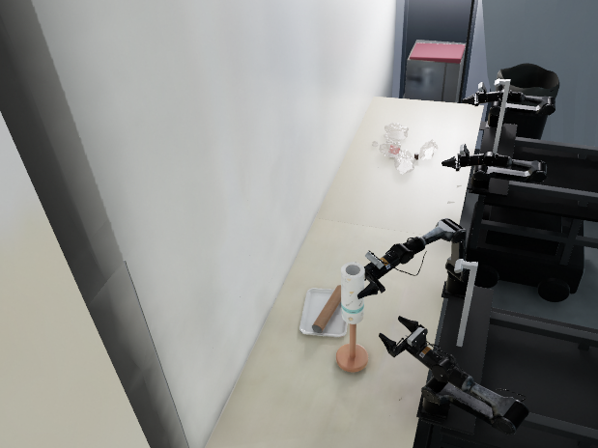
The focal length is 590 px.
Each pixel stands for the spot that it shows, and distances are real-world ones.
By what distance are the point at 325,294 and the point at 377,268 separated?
590mm

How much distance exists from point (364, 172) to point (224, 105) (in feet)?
5.328

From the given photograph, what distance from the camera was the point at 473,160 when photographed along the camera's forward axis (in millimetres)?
2998

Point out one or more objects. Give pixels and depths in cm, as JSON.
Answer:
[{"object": "white paper towel roll", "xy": [352, 310], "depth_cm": 210.6}, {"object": "wooden paper towel holder", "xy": [353, 351], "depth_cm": 230.9}, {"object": "brown empty cardboard tube", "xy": [319, 323], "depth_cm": 243.6}]

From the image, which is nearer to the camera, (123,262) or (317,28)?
(123,262)

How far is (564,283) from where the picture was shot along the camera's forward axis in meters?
3.388

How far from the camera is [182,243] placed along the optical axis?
1687mm

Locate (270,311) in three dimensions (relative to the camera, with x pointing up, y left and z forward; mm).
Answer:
(-384, 127, 2573)

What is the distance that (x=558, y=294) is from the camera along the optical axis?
3.424 metres

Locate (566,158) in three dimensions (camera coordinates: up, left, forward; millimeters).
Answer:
(372, -1526, 3384)

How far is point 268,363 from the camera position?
2367 millimetres

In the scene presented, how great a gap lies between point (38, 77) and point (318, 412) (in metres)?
1.592

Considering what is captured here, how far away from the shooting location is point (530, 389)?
227.5cm

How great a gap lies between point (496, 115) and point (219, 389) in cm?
229.7

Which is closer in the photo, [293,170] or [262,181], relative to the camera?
[262,181]

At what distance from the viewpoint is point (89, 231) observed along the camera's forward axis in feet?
4.150

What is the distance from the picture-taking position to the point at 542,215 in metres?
3.427

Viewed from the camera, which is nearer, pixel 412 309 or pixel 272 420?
pixel 272 420
